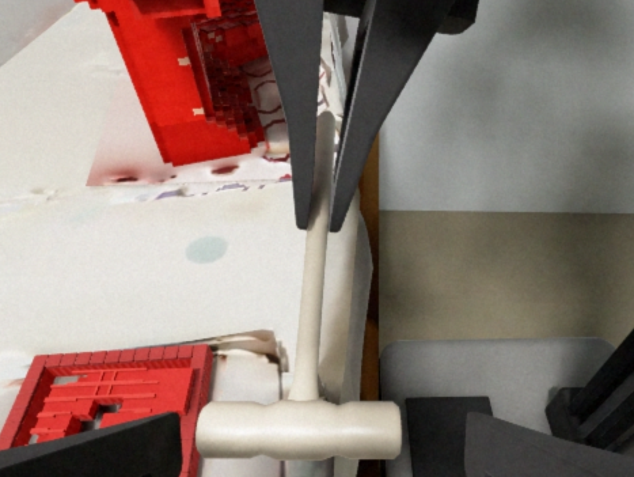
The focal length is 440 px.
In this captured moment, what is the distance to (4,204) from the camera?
353mm

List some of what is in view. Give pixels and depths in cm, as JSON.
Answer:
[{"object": "small cream mallet", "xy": [246, 427], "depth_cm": 9.3}]

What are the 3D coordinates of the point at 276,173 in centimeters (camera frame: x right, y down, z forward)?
(-3.1, -5.1, 35.7)

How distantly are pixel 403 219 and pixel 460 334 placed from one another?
1.444ft

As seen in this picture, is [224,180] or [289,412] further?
[224,180]

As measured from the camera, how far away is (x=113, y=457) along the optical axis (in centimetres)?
7.5

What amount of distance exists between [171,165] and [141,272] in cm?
11.4

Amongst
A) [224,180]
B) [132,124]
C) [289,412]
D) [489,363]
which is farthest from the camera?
[489,363]

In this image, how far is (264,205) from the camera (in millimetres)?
333

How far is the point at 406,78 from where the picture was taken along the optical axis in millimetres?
114

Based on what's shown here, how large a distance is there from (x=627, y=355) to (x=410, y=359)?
0.382 m

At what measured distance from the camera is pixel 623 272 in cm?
115.3

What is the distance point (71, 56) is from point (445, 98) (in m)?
0.851

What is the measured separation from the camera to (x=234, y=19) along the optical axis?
0.440 m

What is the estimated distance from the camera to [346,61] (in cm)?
107.9

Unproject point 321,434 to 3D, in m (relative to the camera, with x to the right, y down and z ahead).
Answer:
(0.001, 0.042, 0.091)

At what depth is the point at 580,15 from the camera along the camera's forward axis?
3.110 ft

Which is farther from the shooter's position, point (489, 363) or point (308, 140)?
point (489, 363)
